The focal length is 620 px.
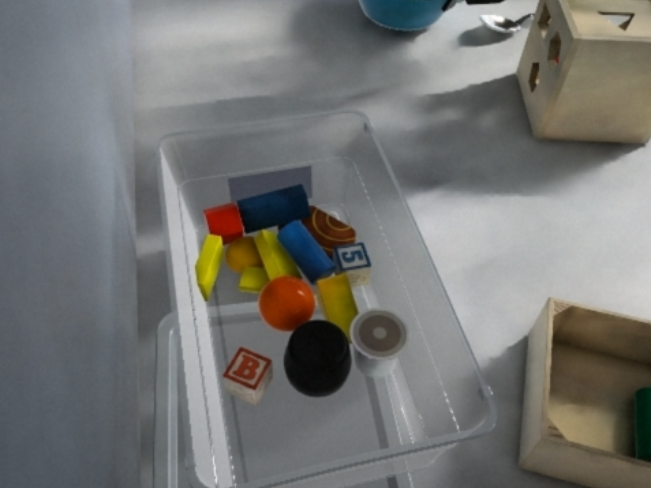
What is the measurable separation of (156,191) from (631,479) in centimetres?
52.6

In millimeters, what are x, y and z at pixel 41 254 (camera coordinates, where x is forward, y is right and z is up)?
(308, -142, -5)

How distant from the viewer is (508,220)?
67.4 cm

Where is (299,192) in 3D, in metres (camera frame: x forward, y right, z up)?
(0.610, -0.026, 0.051)

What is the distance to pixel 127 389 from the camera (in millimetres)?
482

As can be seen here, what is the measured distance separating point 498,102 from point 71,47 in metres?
0.55

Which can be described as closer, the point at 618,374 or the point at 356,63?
the point at 618,374

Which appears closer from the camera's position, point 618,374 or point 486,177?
point 618,374

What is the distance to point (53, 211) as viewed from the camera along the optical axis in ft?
1.12

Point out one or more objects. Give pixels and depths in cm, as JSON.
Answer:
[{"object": "light wood box", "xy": [577, 436], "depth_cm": 51.7}, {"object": "small yellow block", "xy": [255, 277], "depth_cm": 57.6}, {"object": "yellow toy block", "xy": [208, 262], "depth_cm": 56.7}, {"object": "blue bowl", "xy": [421, 18], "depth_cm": 86.4}, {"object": "wooden shape sorter cube", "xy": [646, 72], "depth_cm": 68.2}]

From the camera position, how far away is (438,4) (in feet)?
2.77

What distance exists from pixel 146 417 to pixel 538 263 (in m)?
0.41

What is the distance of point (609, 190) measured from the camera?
27.91 inches

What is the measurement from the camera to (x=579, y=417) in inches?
20.77

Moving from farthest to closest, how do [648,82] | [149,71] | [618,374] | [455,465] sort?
[149,71], [648,82], [618,374], [455,465]

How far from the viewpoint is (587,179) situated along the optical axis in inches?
28.31

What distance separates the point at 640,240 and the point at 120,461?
0.56 metres

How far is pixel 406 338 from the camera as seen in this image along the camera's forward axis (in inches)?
19.90
